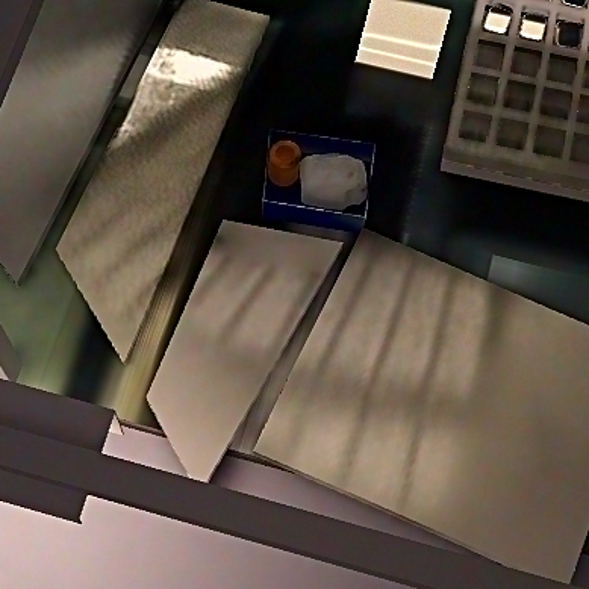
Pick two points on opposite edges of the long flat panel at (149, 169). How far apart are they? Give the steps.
Physical size ≈ 16.0 cm
Endpoints: (105, 151), (198, 190)
Apparent size = √((198 − 105)² + (190 − 151)²) = 101 px
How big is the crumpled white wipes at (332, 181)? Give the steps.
Physical size ≈ 9.7 cm
Endpoints: (301, 181), (366, 181)
Apparent size = 366 − 301 = 65 px
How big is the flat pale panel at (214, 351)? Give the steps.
Physical size ≈ 36.0 cm
Endpoints: (166, 437), (284, 231)
Apparent size = √((284 − 166)² + (437 − 231)²) = 237 px
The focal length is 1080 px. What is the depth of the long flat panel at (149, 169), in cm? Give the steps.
Depth = focal length × physical size / apparent size = 1080 × 16.0 / 101 = 171.1 cm
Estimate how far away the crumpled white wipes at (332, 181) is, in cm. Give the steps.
Depth = focal length × physical size / apparent size = 1080 × 9.7 / 65 = 161.2 cm
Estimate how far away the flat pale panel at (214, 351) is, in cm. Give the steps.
Depth = focal length × physical size / apparent size = 1080 × 36.0 / 237 = 164.1 cm
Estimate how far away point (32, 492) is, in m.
1.103
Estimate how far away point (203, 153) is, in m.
1.670
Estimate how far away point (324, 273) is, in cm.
159.5
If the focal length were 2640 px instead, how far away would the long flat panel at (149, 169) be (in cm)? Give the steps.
Depth = focal length × physical size / apparent size = 2640 × 16.0 / 101 = 418.2 cm
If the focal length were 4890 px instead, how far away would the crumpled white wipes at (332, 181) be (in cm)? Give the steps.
Depth = focal length × physical size / apparent size = 4890 × 9.7 / 65 = 729.7 cm
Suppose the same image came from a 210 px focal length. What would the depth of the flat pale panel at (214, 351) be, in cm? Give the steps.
Depth = focal length × physical size / apparent size = 210 × 36.0 / 237 = 31.9 cm
